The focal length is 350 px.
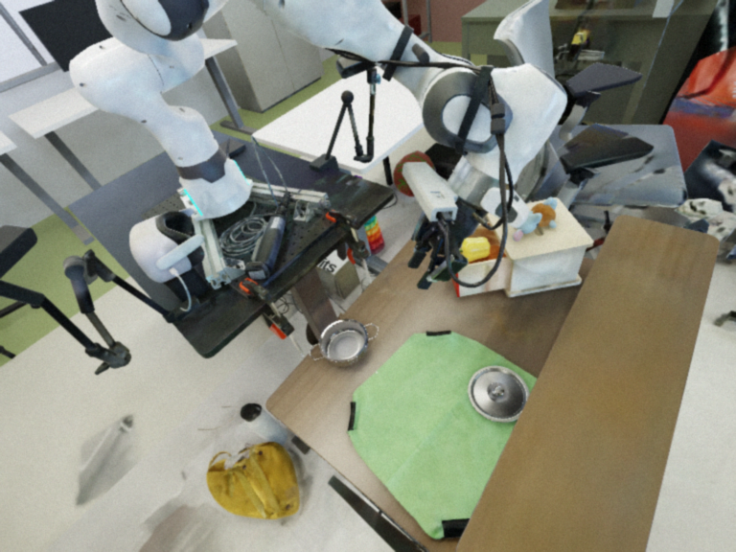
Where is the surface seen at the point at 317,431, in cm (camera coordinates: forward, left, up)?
(61.5, 8.8, -27.2)

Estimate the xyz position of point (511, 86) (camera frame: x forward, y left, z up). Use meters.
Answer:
(0.434, -0.176, 0.233)

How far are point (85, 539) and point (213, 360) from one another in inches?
28.11

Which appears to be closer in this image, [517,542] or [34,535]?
[517,542]

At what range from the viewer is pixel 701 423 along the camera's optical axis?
3.635 ft

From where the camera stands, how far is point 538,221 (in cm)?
65.6

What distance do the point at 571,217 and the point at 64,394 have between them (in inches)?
86.16

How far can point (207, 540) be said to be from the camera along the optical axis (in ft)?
3.790

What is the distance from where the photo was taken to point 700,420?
1.113 meters

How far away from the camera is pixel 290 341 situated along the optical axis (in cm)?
161.9

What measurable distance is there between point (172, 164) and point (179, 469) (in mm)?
1148

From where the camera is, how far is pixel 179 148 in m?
0.773

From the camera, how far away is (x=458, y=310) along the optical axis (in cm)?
72.7

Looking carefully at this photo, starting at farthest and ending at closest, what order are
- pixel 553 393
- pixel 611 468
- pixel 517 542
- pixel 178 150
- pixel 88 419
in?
1. pixel 88 419
2. pixel 178 150
3. pixel 553 393
4. pixel 611 468
5. pixel 517 542

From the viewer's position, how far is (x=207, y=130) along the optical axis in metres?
0.802

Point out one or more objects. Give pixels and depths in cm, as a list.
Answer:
- silver pot lid (489, 397): 58.9 cm
- green towel (406, 406): 61.1 cm
- plush toy (546, 214): 66.6 cm

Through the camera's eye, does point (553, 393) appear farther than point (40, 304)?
No

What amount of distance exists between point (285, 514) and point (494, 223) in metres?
1.085
